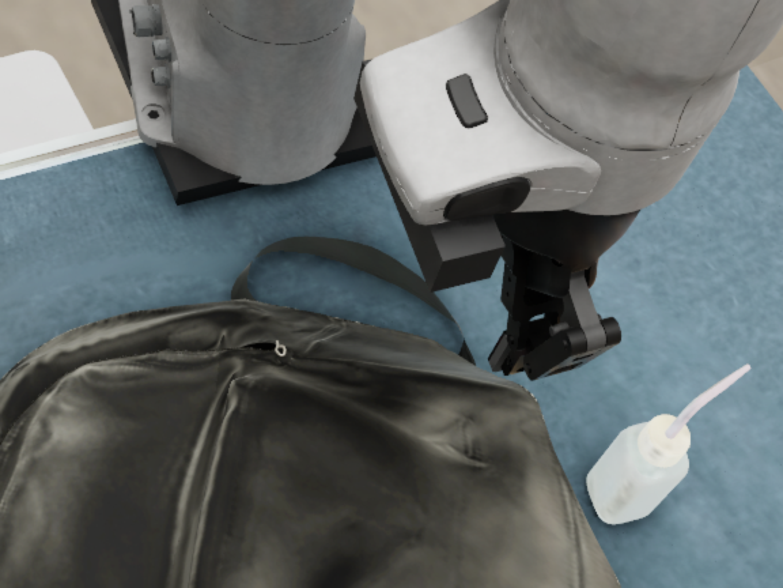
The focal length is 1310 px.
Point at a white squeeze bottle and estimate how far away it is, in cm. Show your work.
Location: (643, 486)
Opposite edges: (604, 452), (660, 500)
Size in pixels = sqrt((660 - 604)**2 + (500 - 452)**2) = 74 px
True size ~ 5.1 cm
Distance from the camera = focal length * true size / size in pixels = 1310 * 5.1 / 74 = 90.3 cm
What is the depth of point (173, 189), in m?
0.966
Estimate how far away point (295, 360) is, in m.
0.856
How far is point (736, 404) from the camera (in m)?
1.006
